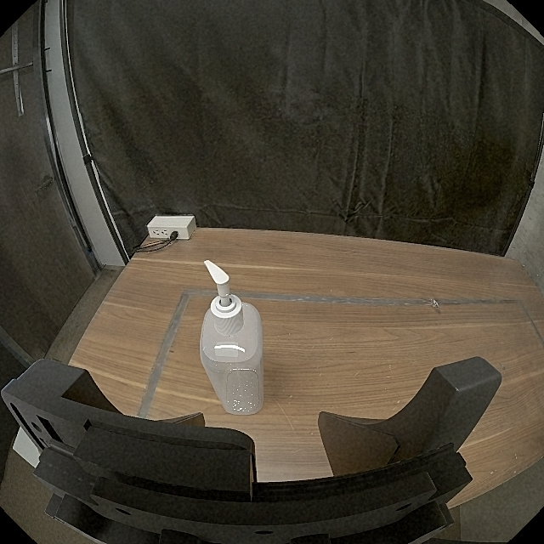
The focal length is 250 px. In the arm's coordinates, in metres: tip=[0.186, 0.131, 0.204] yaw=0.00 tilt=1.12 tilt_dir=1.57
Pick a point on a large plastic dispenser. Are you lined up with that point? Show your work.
Large plastic dispenser: pixel (242, 393)
Spot straight below the gripper: (263, 454)
Offset right in the image: about -0.023 m
Offset up in the image: about 0.067 m
Image right, in the arm's axes = (cos(yaw), sin(yaw)) = (cos(0.00), sin(0.00)) = (1.000, 0.000)
Image up, in the arm's axes = (-sin(yaw), cos(yaw)) = (0.000, 1.000)
Move = offset right * image right + offset up * image up = -0.023 * (1.000, 0.000) + 0.067 * (0.000, 1.000) = (-0.023, 0.067) m
Goal = tip + move = (0.186, 0.131) + (-0.023, 0.067) = (0.163, 0.198) m
Length of the move = sqrt((-0.023)^2 + 0.067^2) = 0.071 m
Lined up (within 0.02 m)? 0.071 >= 0.02, so no
